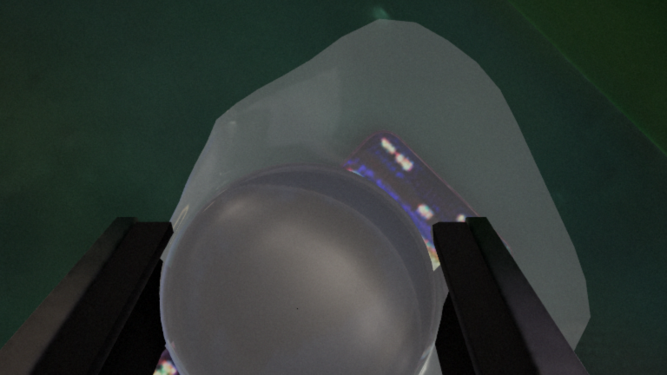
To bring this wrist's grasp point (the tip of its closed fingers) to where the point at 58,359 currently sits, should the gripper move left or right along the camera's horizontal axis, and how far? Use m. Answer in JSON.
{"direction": "left", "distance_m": 0.033}

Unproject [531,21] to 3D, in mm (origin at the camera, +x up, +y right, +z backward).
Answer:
(65, 77, -168)

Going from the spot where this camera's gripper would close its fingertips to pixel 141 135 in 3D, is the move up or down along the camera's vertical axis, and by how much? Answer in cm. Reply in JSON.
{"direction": "up", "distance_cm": 3.3}

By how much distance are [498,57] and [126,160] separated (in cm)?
14.8

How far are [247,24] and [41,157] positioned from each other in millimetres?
92

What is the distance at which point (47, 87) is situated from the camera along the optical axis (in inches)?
6.38

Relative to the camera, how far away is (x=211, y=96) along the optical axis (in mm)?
164

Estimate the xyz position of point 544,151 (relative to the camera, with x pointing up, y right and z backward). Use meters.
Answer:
(0.014, 0.082, -0.168)

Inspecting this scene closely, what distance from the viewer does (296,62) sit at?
16.5 cm

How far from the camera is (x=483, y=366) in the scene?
0.202 feet

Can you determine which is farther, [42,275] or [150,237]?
[42,275]

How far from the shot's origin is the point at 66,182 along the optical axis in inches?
6.39

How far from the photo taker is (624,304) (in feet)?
0.555

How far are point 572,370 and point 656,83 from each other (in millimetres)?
158

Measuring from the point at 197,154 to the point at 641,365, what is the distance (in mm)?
191

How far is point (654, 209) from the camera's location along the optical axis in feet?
0.556

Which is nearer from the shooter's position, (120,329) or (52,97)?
(120,329)

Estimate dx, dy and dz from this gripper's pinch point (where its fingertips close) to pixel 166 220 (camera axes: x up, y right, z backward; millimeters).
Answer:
(1, -56, -62)

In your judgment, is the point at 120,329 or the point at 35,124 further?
the point at 35,124

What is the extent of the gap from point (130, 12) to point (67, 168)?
0.064m

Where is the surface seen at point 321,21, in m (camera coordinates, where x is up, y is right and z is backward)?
(0.064, -0.004, -0.165)

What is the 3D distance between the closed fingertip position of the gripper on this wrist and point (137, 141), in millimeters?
96

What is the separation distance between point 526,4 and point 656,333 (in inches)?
5.45

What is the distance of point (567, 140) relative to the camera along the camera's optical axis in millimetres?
168

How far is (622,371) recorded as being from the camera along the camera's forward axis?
0.555 feet
